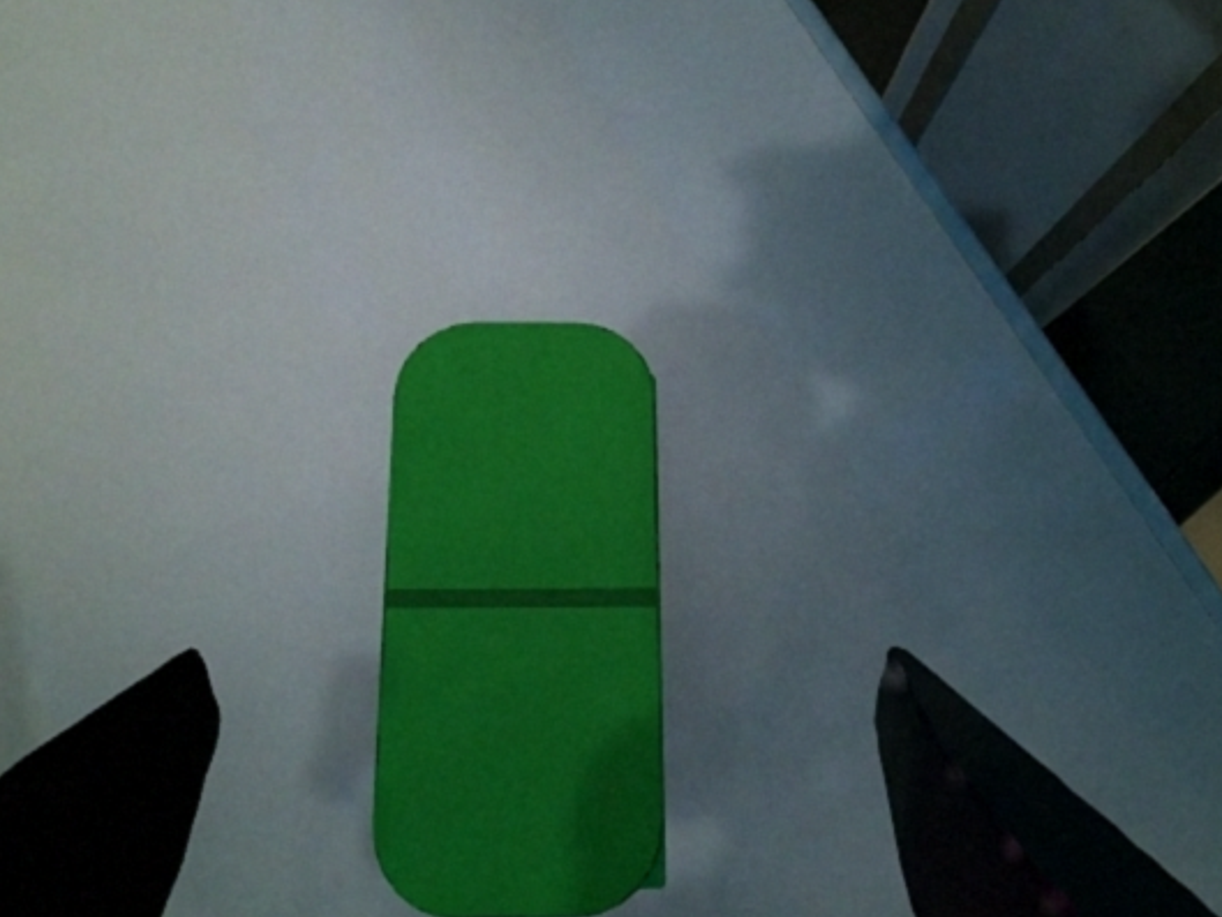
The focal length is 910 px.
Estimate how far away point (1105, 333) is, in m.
0.693
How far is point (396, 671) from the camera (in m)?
0.089
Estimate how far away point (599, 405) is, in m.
0.096
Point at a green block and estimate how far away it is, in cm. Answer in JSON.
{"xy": [488, 724], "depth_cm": 8.8}
